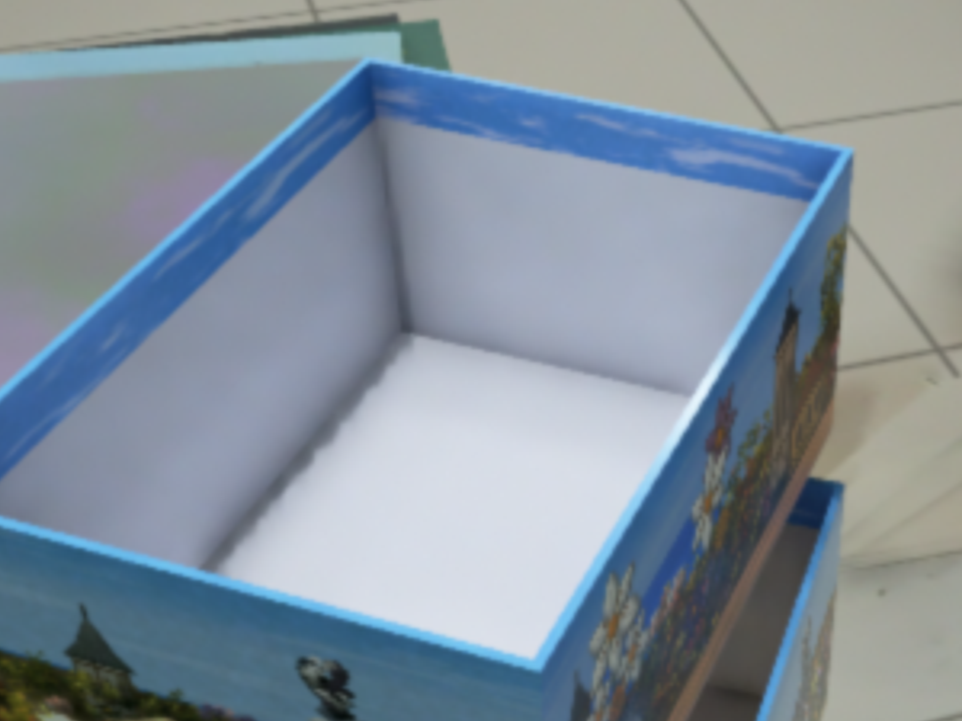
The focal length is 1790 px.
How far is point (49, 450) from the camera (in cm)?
40.3
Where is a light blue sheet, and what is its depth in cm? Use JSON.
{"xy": [30, 65], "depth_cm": 88.1}
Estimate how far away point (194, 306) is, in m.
0.445
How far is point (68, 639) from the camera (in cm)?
36.8
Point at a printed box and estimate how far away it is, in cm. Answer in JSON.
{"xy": [524, 386], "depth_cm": 54.1}
